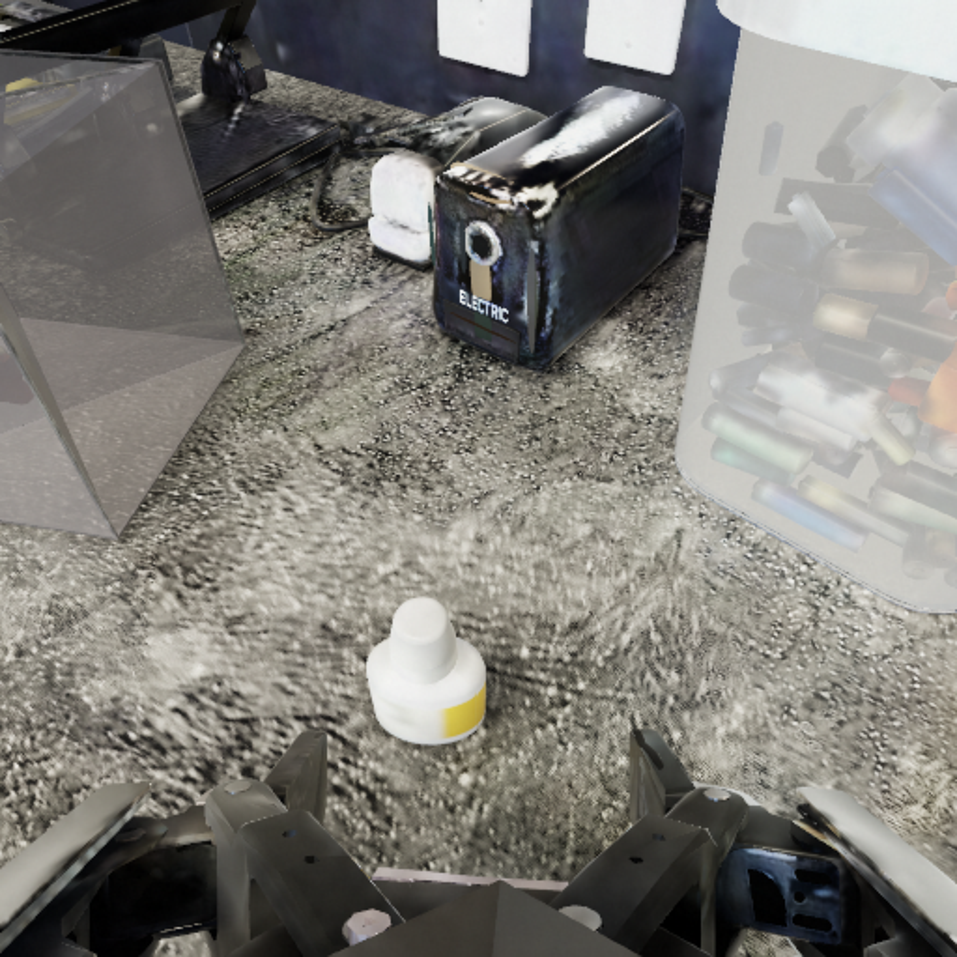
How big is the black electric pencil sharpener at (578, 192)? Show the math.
Real span ≈ 18.9 cm
Edges: (437, 323), (674, 104)
Span in the image = √((674 − 437)² + (323 − 104)²) = 323 px
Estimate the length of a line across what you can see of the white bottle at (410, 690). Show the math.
Real span ≈ 4.0 cm
Edges: (370, 692), (485, 689)
Span in the image = √((485 − 370)² + (692 − 689)²) = 115 px
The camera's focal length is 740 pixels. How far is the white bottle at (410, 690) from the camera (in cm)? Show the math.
Depth = focal length × real span ÷ span in the image = 740 × 4.0 ÷ 115 = 25.7 cm
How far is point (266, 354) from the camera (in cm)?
43.7
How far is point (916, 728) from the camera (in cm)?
28.0
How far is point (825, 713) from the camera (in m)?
0.28
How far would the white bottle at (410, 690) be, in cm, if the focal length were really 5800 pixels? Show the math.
Depth = focal length × real span ÷ span in the image = 5800 × 4.0 ÷ 115 = 201.7 cm
